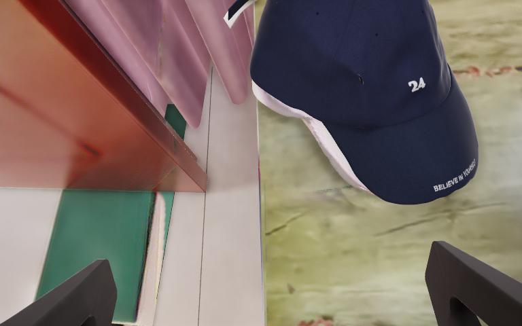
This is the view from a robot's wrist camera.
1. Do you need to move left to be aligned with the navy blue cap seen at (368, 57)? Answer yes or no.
no
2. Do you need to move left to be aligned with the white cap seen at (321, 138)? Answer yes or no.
no
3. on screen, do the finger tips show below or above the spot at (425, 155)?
The finger tips appear below the spot at (425, 155) in the frame.
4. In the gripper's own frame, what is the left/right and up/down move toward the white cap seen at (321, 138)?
It's 0.060 meters to the right and 0.099 meters down.
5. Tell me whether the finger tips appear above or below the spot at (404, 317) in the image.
In the image, the finger tips are above the spot at (404, 317).
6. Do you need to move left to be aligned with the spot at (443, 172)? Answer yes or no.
no
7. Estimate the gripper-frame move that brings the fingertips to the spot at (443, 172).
The fingertips will meet the spot at (443, 172) after a gripper-frame move of 0.169 meters to the right, 0.112 meters down and 0.238 meters forward.
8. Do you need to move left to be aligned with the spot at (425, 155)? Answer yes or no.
no
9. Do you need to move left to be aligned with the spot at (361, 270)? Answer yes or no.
no
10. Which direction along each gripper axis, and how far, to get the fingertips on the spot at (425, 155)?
The hand-frame displacement from the fingertips to the spot at (425, 155) is 0.152 meters to the right, 0.098 meters down and 0.245 meters forward.
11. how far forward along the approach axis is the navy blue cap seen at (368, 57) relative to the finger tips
0.263 meters along the approach axis.
